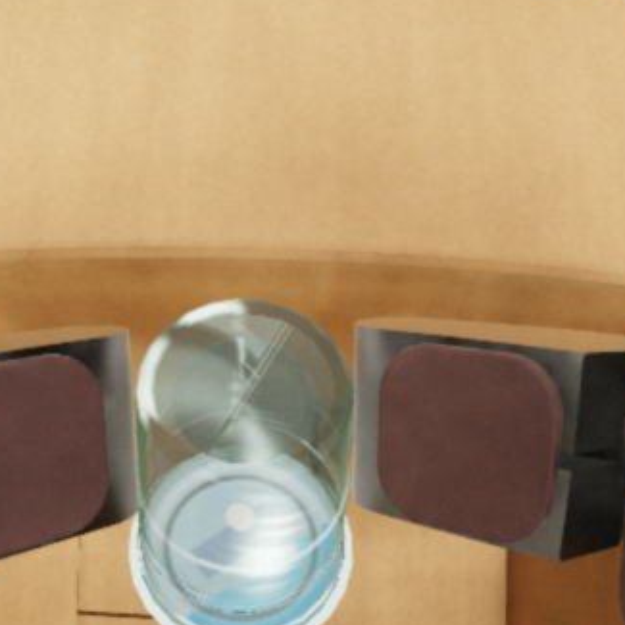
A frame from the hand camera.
Work out whether the clear water cup at (210, 556) or pixel (506, 72) is the more distant one. Answer: pixel (506, 72)
Next, the distance between pixel (524, 270) and the clear water cup at (210, 556). Answer in centimetres. Answer: 11.5
Would pixel (60, 289) be farther from the viewpoint than pixel (614, 368)? Write 1 for yes and 0 for no. Answer: 1
